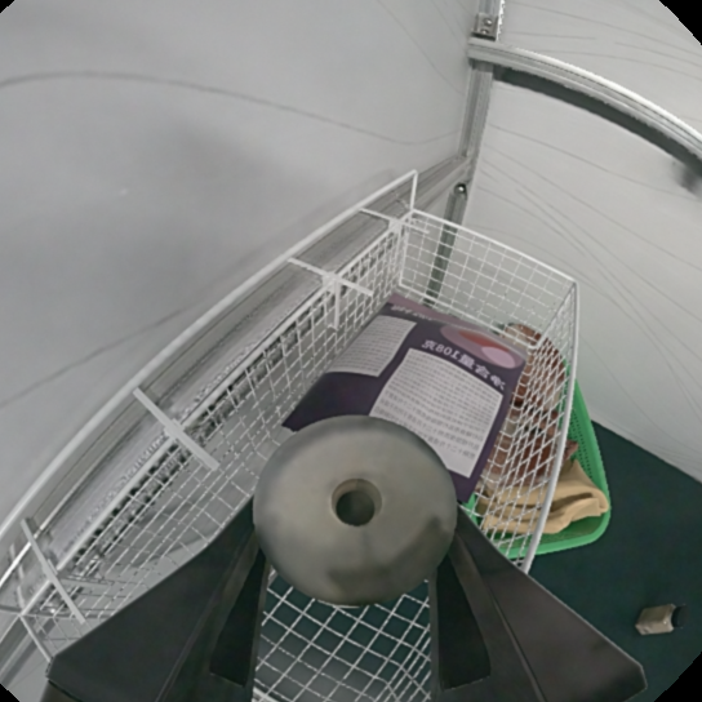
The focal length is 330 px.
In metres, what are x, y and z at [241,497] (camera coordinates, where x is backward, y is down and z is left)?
(-0.290, 0.146, 0.107)

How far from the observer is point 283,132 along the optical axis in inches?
5.30

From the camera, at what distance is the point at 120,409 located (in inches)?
4.75

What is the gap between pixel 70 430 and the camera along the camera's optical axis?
0.096m

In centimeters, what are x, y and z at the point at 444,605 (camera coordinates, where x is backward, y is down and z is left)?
(-6.9, 7.0, -2.7)

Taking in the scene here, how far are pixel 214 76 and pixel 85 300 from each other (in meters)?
0.097

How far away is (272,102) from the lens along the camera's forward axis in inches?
4.65

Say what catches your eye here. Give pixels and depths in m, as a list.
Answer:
- white wire basket (203, 458): 0.109 m

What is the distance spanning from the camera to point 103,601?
0.443 feet

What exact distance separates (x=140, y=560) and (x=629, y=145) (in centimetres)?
68.2

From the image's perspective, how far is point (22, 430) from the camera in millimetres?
74

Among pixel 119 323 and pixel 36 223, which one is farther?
pixel 119 323

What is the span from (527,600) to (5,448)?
16.1 centimetres

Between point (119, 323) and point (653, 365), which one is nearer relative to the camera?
point (119, 323)

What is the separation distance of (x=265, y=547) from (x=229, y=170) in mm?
140

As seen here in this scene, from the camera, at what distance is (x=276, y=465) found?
7.8cm

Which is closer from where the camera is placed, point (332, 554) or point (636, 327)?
point (332, 554)

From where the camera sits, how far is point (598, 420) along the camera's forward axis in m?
0.594
